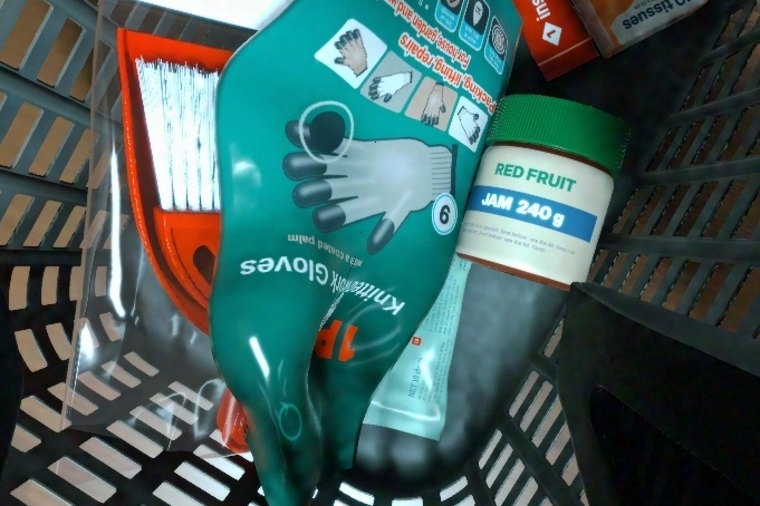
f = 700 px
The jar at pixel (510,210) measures 2.5 in across.
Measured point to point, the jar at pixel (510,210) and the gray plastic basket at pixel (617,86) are 4.6 in apart.
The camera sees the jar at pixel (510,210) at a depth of 12.9 in.
